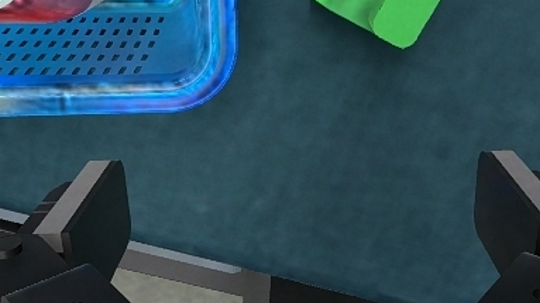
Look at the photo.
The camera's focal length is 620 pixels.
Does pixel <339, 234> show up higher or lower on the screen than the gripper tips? In the picture, pixel <339, 234> appears lower than the gripper tips.
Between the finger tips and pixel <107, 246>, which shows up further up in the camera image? The finger tips are further up in the camera image.
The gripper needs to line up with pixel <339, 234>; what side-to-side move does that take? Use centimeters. For pixel <339, 234>: 3.1 cm to the right.
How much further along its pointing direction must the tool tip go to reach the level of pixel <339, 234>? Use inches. 9.9 in in the pointing direction.
